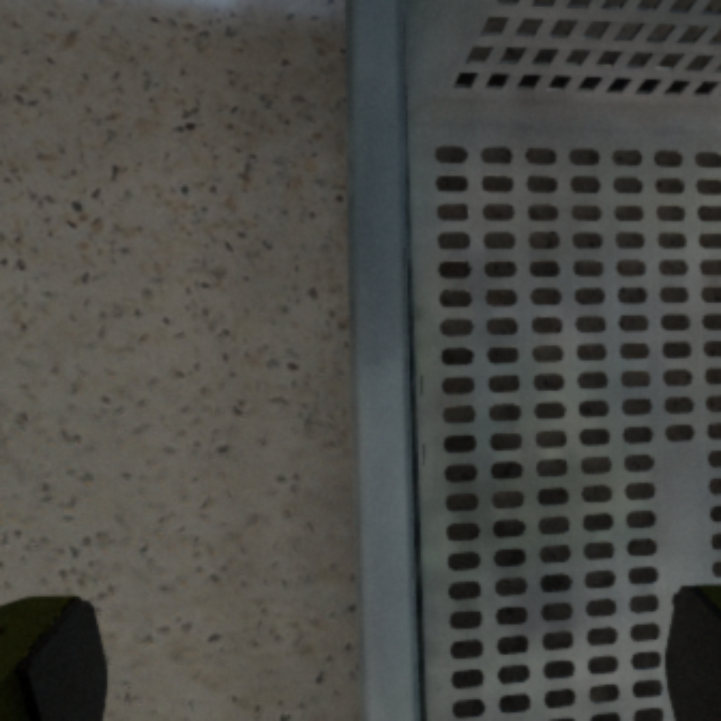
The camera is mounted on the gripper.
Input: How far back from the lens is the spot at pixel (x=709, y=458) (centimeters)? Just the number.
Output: 33.4
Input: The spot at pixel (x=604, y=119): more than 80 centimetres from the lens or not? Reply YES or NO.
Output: NO
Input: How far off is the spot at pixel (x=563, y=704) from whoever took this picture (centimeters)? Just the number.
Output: 32.0
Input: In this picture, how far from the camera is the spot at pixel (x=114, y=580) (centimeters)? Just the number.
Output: 29.2
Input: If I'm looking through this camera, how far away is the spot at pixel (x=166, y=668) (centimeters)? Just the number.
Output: 29.4
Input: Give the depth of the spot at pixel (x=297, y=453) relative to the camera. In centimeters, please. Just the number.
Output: 30.5
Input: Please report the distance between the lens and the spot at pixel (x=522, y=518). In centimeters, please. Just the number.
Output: 31.3
